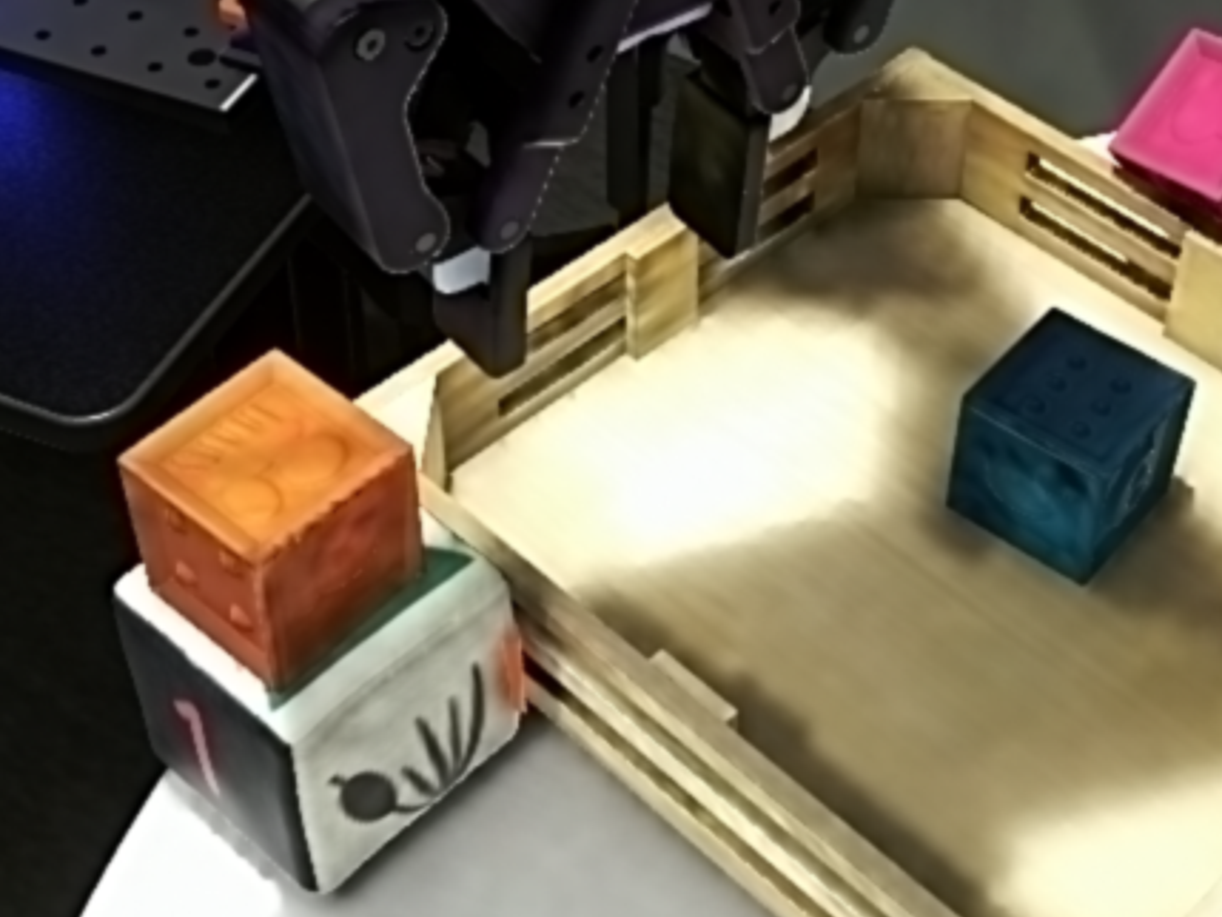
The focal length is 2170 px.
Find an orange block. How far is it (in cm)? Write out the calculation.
Location: (217, 511)
Edge pixels: (188, 408), (367, 618)
Size in pixels = √((367 − 188)² + (618 − 408)²) = 276 px
Physical size ≈ 7.4 cm
Depth = focal length × physical size / size in pixels = 2170 × 7.4 / 276 = 58.2 cm
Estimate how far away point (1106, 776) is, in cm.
64.4
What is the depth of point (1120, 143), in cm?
76.4
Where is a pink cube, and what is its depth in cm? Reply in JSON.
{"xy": [1203, 121], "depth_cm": 75.0}
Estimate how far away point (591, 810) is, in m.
0.637
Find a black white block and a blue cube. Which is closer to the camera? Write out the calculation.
Black white block: at (272, 773), depth ≈ 57.2 cm
Blue cube: at (1086, 459), depth ≈ 66.5 cm
Depths: 57.2 < 66.5
Closer to the camera: black white block
